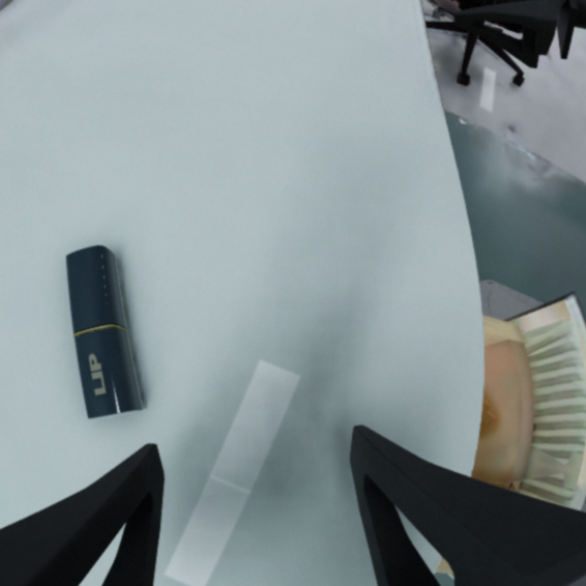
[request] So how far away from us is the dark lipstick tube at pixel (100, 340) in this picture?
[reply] The depth is 13.8 centimeters.
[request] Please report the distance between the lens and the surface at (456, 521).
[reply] The surface at (456, 521) sits about 4.8 centimeters away.
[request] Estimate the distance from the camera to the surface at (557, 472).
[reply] Close to 23.9 centimeters.
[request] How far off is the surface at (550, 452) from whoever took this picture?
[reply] I'd estimate 25.7 centimeters.
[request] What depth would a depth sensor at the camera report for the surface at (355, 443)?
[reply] Depth: 10.1 centimeters.
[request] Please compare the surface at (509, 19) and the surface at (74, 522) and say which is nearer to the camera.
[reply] The surface at (74, 522) is closer to the camera.
